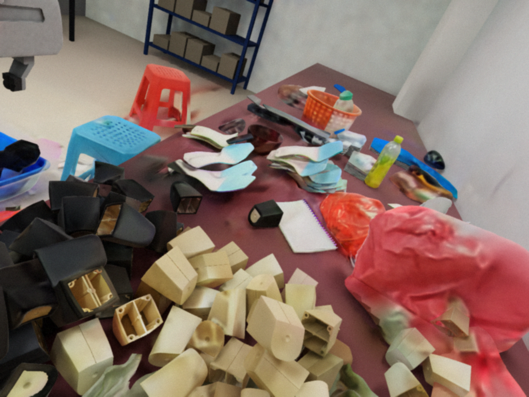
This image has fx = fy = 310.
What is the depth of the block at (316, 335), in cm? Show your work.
Actual size ≈ 7.0 cm
Edges: (312, 350), (324, 310)
Apparent size = √((324 - 312)² + (350 - 310)²) = 42 px
Depth = focal length · actual size / apparent size = 310 · 7.0 / 42 = 51.7 cm
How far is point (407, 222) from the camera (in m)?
0.641
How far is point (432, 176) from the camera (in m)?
1.607
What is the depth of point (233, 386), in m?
0.429
